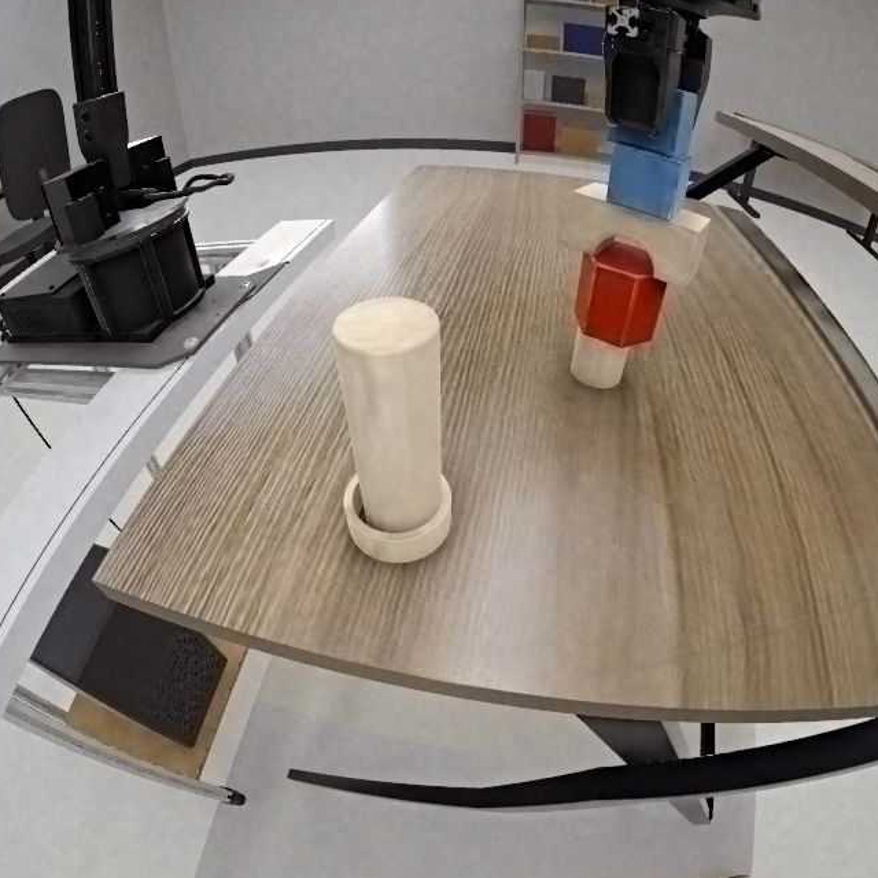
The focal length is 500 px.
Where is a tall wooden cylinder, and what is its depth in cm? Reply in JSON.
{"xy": [398, 406], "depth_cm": 13.4}
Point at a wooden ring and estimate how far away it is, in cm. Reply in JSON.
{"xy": [431, 541], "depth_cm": 17.9}
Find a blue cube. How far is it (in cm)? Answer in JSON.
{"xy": [627, 181], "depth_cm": 17.0}
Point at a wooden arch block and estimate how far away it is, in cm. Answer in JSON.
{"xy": [586, 211], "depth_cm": 19.4}
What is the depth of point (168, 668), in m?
0.533
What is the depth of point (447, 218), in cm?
42.7
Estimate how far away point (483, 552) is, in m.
0.186
